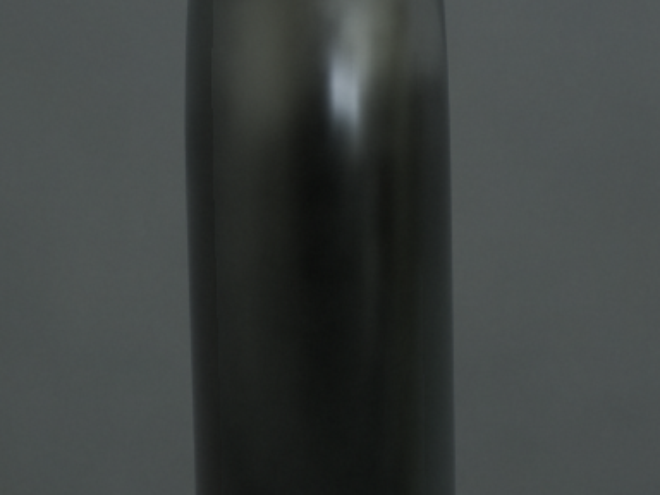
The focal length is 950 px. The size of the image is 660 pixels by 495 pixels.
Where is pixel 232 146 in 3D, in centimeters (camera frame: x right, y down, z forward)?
(-0.6, -0.6, 5.8)

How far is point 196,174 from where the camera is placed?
0.061 m

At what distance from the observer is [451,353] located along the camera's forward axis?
0.063 metres

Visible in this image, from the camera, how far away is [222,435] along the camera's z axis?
0.060 metres

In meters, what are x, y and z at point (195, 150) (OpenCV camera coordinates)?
(-0.009, -0.006, 0.061)

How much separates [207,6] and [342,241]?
0.71 inches

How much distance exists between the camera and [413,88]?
5.9 centimetres

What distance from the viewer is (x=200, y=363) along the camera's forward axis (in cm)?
6.2

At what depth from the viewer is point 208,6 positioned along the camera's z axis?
61 mm

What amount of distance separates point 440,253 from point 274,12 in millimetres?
18

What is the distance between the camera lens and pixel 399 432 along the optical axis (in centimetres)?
5.9

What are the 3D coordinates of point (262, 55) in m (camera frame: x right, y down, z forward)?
(-0.004, -0.012, 0.058)

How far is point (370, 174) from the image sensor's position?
0.057 meters

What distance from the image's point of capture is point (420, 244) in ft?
0.194
